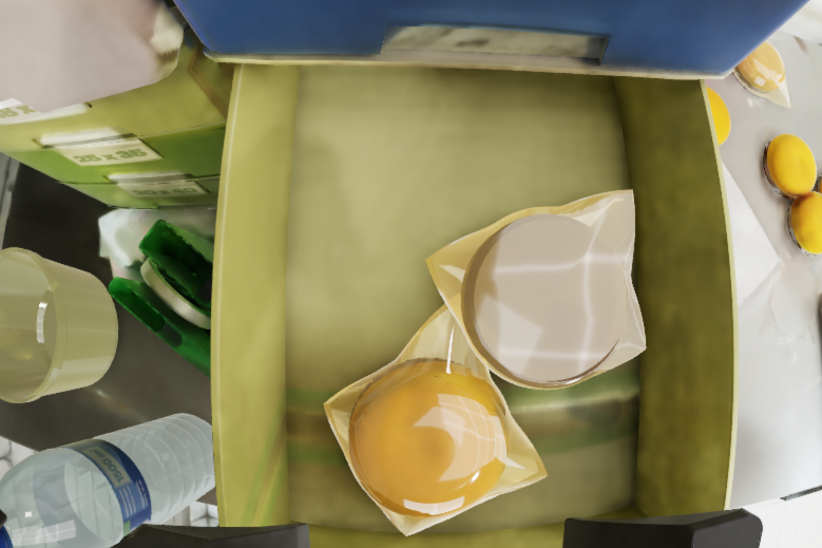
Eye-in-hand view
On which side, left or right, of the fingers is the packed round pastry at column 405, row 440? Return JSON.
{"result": "left"}

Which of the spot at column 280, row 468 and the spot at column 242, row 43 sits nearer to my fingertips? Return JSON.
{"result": "spot at column 280, row 468"}

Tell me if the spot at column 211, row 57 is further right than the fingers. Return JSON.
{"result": false}

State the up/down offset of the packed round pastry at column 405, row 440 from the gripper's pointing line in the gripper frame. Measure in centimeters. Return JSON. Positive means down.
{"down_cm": -2.0}

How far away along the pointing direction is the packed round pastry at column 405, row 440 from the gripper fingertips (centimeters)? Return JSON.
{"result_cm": 6.8}

